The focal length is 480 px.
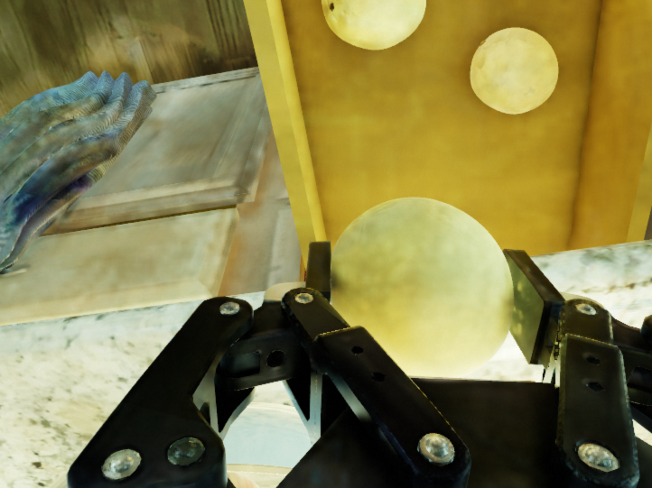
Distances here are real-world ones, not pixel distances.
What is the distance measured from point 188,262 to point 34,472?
21.0 centimetres

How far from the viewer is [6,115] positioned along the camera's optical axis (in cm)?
54.0

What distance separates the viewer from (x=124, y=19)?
1042 mm

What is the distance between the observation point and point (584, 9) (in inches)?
14.13

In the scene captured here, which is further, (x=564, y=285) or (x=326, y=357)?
(x=564, y=285)

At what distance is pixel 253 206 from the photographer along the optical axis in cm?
54.3

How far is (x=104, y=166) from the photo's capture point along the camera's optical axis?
58.4cm

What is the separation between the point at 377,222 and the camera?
142 millimetres

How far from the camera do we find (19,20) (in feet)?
3.42

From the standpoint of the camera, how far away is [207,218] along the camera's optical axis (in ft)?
1.51

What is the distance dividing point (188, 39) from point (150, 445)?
113.3 cm

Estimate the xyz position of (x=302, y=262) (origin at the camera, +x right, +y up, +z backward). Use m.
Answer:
(-0.022, -0.018, -0.447)

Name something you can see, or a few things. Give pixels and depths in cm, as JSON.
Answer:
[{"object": "lemon", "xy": [527, 74], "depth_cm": 32.9}, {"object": "blue-grey towel", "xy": [57, 145], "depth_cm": 52.3}]

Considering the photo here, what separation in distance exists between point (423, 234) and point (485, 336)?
34 millimetres

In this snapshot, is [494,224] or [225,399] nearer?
[225,399]

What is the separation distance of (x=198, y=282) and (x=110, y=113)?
35.1 centimetres

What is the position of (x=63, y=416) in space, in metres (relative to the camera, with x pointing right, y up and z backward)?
(-0.193, -0.127, -0.356)
